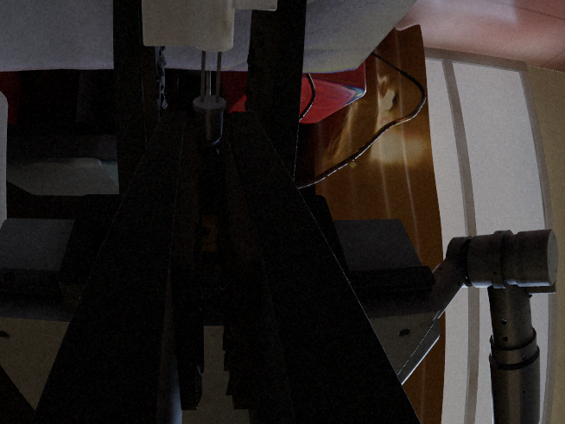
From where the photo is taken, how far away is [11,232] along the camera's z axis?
130mm

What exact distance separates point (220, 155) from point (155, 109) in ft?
0.076

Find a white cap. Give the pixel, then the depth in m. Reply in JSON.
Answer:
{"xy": [196, 4], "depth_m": 0.059}

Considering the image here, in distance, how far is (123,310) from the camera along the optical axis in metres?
0.031

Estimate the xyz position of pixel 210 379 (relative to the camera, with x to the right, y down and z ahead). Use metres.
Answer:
(-0.023, 0.058, 0.140)

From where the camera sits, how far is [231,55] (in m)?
0.246

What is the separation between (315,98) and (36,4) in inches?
36.56

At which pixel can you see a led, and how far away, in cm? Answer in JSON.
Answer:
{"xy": [212, 104], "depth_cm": 7.1}

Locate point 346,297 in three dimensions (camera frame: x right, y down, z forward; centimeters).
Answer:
(0.5, 0.7, 3.6)

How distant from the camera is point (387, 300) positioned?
132 millimetres

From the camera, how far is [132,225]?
0.042m

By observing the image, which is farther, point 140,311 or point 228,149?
point 228,149

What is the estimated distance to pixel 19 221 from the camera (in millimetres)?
135

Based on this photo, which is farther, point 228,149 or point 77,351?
point 228,149

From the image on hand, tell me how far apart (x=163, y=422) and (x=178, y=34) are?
0.055 m

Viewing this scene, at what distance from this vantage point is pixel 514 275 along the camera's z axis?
0.414 meters

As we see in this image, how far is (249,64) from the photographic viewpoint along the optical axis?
0.100m
